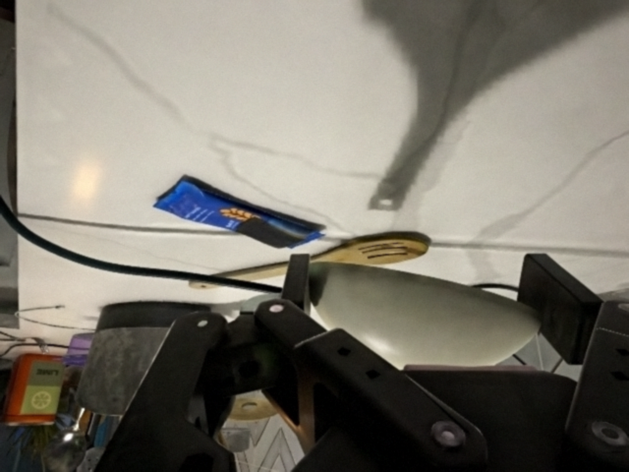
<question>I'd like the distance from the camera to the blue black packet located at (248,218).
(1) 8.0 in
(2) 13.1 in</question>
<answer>(2) 13.1 in</answer>
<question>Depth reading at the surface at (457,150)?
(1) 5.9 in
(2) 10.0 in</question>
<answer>(2) 10.0 in</answer>
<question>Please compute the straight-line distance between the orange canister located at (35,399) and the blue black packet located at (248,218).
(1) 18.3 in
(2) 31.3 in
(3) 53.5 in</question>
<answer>(3) 53.5 in</answer>
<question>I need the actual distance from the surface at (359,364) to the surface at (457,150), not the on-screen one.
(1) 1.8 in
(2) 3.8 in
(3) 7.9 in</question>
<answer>(3) 7.9 in</answer>
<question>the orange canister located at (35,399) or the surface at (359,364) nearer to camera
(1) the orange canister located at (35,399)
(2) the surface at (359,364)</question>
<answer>(2) the surface at (359,364)</answer>
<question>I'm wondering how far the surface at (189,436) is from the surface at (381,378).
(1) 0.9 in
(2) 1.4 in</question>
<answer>(2) 1.4 in</answer>
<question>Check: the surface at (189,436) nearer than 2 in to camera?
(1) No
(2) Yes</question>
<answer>(1) No</answer>
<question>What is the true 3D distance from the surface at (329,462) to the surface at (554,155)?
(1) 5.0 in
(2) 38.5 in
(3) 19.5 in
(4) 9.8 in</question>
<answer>(4) 9.8 in</answer>
